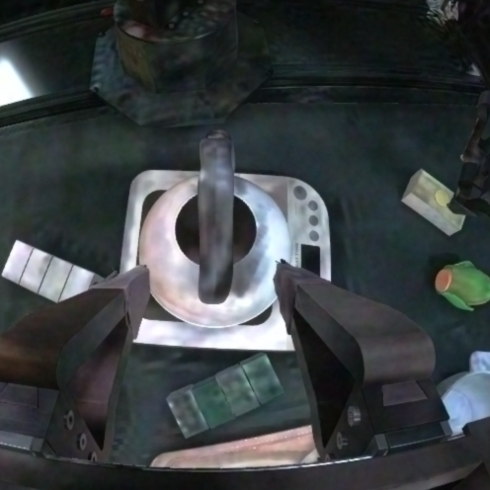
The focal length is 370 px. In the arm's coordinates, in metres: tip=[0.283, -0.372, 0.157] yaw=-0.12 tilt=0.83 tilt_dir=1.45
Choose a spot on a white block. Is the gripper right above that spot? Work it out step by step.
White block: at (59, 280)
Spot straight below the gripper: (212, 307)
Offset right in the image ≈ -0.132 m
Offset up in the image ≈ 0.024 m
Image right, in the arm's axes = (cos(yaw), sin(yaw)) = (cos(-0.12), sin(-0.12)) = (0.993, -0.120)
Image up, in the arm's axes = (-sin(yaw), cos(yaw)) = (0.120, 0.993)
Move = offset right × image right + offset up × image up = -0.132 × (0.993, -0.120) + 0.024 × (0.120, 0.993) = (-0.128, 0.040) m
New position = tip + move = (0.283, -0.372) + (-0.128, 0.040) = (0.155, -0.332) m
Distance to move = √((-0.128)² + 0.040²) = 0.134 m
Lined up (within 0.02 m)? 0.134 ≥ 0.02, so no
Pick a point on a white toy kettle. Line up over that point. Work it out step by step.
White toy kettle: at (223, 273)
Spot straight below the gripper: (212, 307)
Offset right in the image ≈ 0.007 m
Offset up in the image ≈ 0.013 m
Image right, in the arm's axes = (cos(yaw), sin(yaw)) = (cos(-0.12), sin(-0.12)) = (0.993, -0.120)
Image up, in the arm's axes = (-sin(yaw), cos(yaw)) = (0.120, 0.993)
Move = offset right × image right + offset up × image up = 0.007 × (0.993, -0.120) + 0.013 × (0.120, 0.993) = (0.009, 0.012) m
New position = tip + move = (0.283, -0.372) + (0.009, 0.012) = (0.292, -0.360) m
Distance to move = √(0.009² + 0.012²) = 0.015 m
Lined up to begin with (within 0.02 m)? 0.015 < 0.02, so yes
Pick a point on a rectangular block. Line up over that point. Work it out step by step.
Rectangular block: at (431, 196)
Spot straight below the gripper: (212, 307)
Offset right in the image ≈ 0.224 m
Offset up in the image ≈ 0.112 m
Image right, in the arm's axes = (cos(yaw), sin(yaw)) = (cos(-0.12), sin(-0.12)) = (0.993, -0.120)
Image up, in the arm's axes = (-sin(yaw), cos(yaw)) = (0.120, 0.993)
Move = offset right × image right + offset up × image up = 0.224 × (0.993, -0.120) + 0.112 × (0.120, 0.993) = (0.236, 0.084) m
New position = tip + move = (0.283, -0.372) + (0.236, 0.084) = (0.519, -0.288) m
Distance to move = √(0.236² + 0.084²) = 0.251 m
Lined up to begin with (within 0.02 m)? 0.251 ≥ 0.02, so no
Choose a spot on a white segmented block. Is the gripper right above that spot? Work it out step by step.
White segmented block: at (18, 254)
Spot straight below the gripper: (212, 307)
Offset right in the image ≈ -0.178 m
Offset up in the image ≈ 0.046 m
Image right, in the arm's axes = (cos(yaw), sin(yaw)) = (cos(-0.12), sin(-0.12)) = (0.993, -0.120)
Image up, in the arm's axes = (-sin(yaw), cos(yaw)) = (0.120, 0.993)
Move = offset right × image right + offset up × image up = -0.178 × (0.993, -0.120) + 0.046 × (0.120, 0.993) = (-0.171, 0.067) m
New position = tip + move = (0.283, -0.372) + (-0.171, 0.067) = (0.112, -0.305) m
Distance to move = √((-0.171)² + 0.067²) = 0.184 m
Lined up (within 0.02 m)? 0.184 ≥ 0.02, so no
